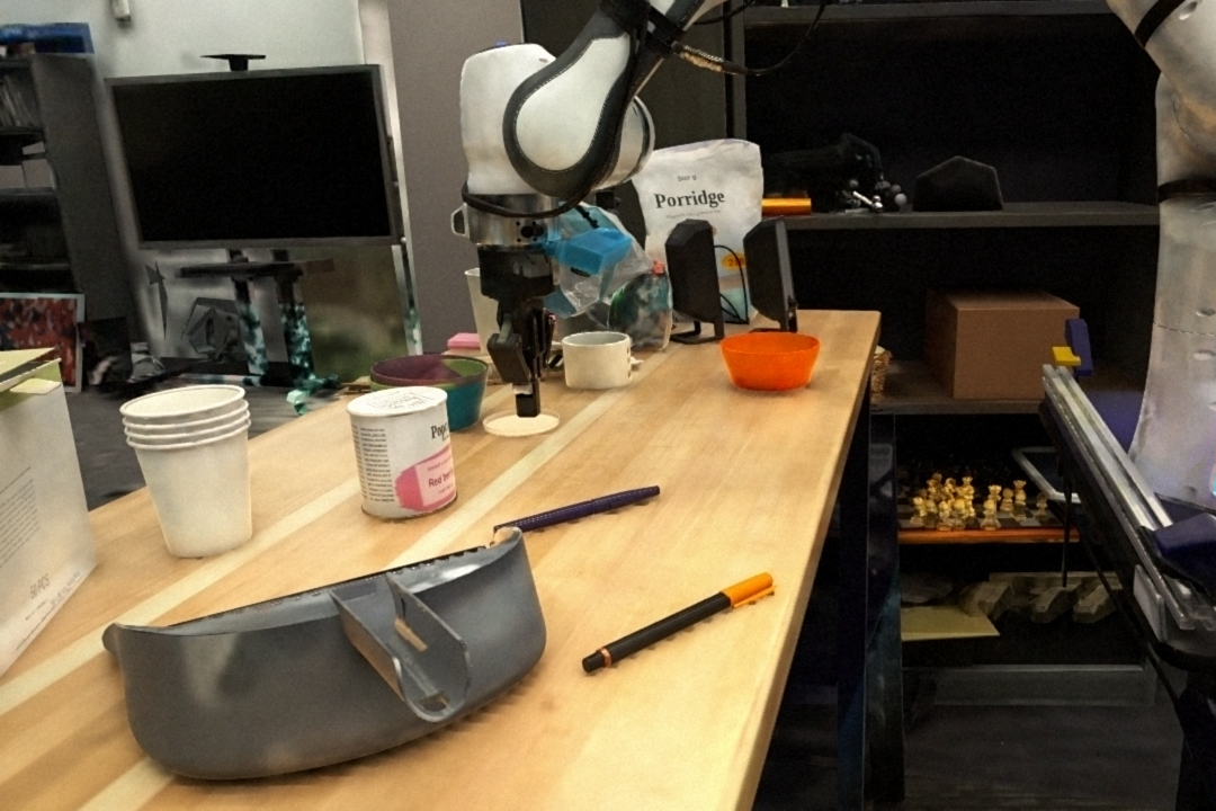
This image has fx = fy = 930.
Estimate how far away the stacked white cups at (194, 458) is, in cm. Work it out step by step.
Real span ≈ 12.9 cm
Edge pixels: (179, 388), (216, 554)
Span in pixels = √((216 - 179)² + (554 - 388)²) = 170 px
Distance = focal length × real span / span in pixels = 930 × 12.9 / 170 = 70.6 cm
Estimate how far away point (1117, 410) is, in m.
1.05
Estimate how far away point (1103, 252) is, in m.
2.28
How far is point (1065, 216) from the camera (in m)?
1.85
